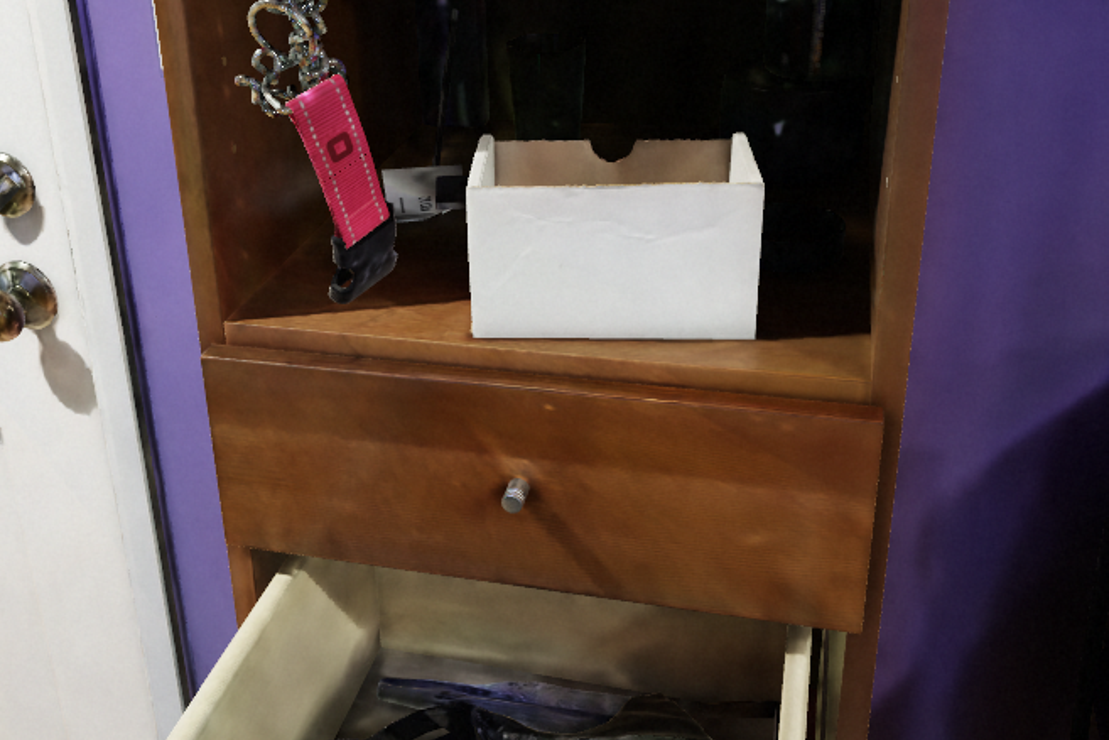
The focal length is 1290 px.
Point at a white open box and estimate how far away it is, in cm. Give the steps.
Position in the image: (554, 215)
Endpoints: (467, 236), (760, 236)
Size in the image = 760 - 467 = 293 px
Physical size ≈ 14.3 cm
Distance = focal length × physical size / size in the image = 1290 × 14.3 / 293 = 63.0 cm
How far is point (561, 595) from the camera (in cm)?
84.7
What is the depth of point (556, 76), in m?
0.860
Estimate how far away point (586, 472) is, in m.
0.649
